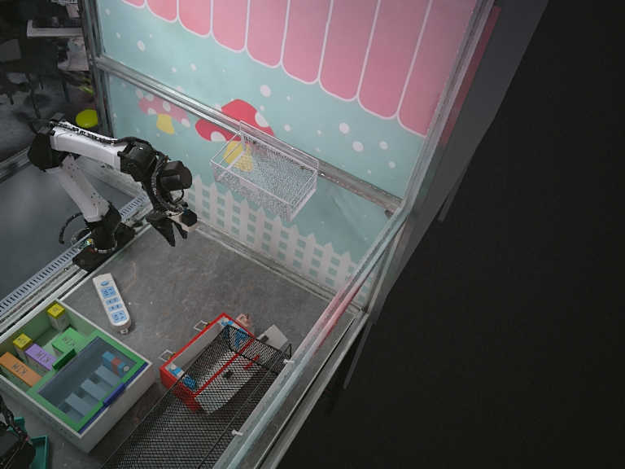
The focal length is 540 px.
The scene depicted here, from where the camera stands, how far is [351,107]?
1.290 meters

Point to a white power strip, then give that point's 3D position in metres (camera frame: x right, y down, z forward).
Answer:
[117, 322], at (-0.524, 0.235, 1.459)

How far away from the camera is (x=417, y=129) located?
1.230 m

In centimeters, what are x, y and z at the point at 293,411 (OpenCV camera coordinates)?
(-5.0, 46.7, 143.0)

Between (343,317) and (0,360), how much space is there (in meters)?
0.896

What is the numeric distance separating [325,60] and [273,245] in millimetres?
683

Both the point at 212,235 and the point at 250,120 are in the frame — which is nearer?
the point at 250,120

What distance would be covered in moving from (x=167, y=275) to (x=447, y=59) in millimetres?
1003

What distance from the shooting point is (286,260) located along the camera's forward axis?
5.817 ft

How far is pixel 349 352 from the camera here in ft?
6.143

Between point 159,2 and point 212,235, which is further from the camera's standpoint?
point 212,235

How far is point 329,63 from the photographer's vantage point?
4.113 ft

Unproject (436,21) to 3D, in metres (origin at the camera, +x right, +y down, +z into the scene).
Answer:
(0.244, -0.419, 1.068)

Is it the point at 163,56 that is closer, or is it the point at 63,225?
the point at 163,56

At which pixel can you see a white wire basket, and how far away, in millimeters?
(252,186), 1373 millimeters

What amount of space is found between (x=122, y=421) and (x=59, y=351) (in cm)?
23.9

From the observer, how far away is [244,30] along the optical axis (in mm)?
1317

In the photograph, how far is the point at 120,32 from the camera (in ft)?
5.026

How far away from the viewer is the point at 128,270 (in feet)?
5.299

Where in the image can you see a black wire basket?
(208, 453)
